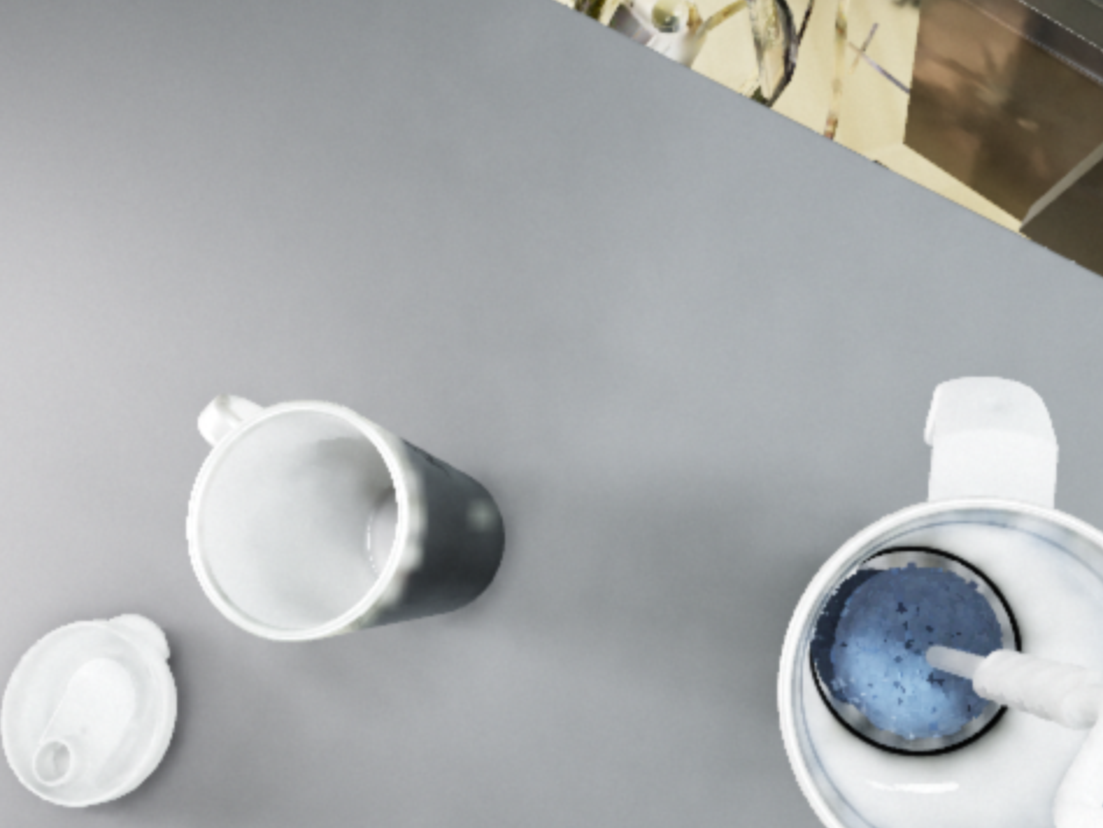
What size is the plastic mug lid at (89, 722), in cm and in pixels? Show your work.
Physical size ≈ 8.6 cm
Opposite edges: (73, 623), (103, 802)
Apparent size = √((103 - 73)² + (802 - 623)²) = 181 px
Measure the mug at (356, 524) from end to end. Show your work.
Physical size ≈ 13.4 cm
Opposite edges: (188, 512), (504, 536)
Apparent size = √((504 - 188)² + (536 - 512)²) = 317 px
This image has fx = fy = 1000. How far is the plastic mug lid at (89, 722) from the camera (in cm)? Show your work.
Distance = focal length × physical size / apparent size = 1000 × 8.6 / 181 = 47.5 cm
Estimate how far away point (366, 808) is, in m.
0.464
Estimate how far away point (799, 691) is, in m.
0.228
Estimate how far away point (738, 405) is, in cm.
45.4
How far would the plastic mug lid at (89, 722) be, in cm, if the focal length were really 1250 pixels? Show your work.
Distance = focal length × physical size / apparent size = 1250 × 8.6 / 181 = 59.4 cm
